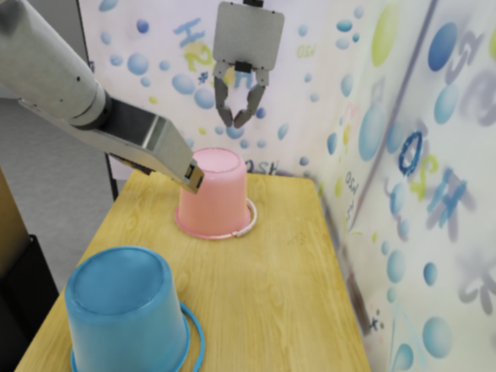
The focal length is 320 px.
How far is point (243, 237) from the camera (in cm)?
83.8
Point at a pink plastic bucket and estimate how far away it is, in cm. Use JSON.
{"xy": [207, 218], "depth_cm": 79.7}
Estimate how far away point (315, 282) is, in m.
0.733
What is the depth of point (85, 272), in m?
0.488
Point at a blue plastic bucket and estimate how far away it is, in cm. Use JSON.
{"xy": [132, 315], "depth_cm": 43.5}
